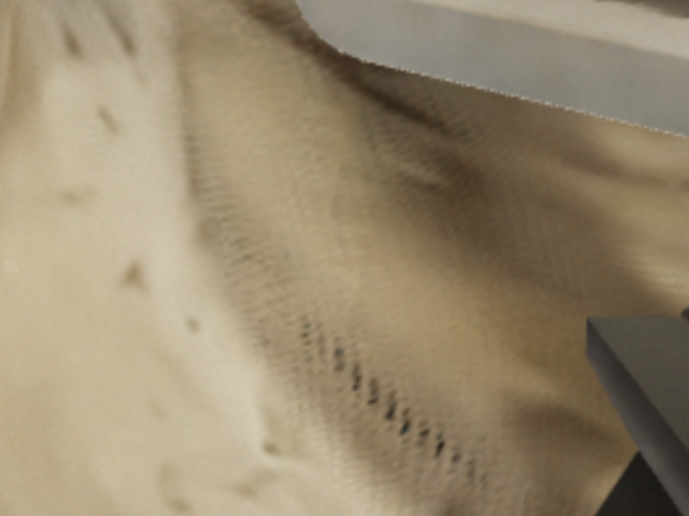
Please tell me whether the spot at pixel column 462, row 72 or the spot at pixel column 472, row 506 is farther from the camera. Use a full sentence. Seen from the camera, of the spot at pixel column 462, row 72 and the spot at pixel column 472, row 506 the further one is the spot at pixel column 472, row 506.
Determine whether the spot at pixel column 501, row 202 is positioned farther from the camera than the spot at pixel column 525, row 87. Yes or no? Yes
Camera distance of the spot at pixel column 530, row 265? Roughly is fine. Use a full sentence. From where the picture was taken, the spot at pixel column 530, row 265 is about 0.31 m away.
How far off is the spot at pixel column 383, row 129 from whoever took this picture? Roughly is fine. Use a full sentence. Looking through the camera, the spot at pixel column 383, row 129 is about 0.28 m away.
Give me the range from the camera to the spot at pixel column 378, row 268. Roughly is fine. Use a full sentence. The distance from the camera to the spot at pixel column 378, row 268 is 0.28 m.
How far off is the spot at pixel column 462, row 72 from the spot at pixel column 472, row 506? Roughly is fine. Use a full sentence. The segment joining the spot at pixel column 472, row 506 and the spot at pixel column 462, row 72 has a length of 0.13 m.
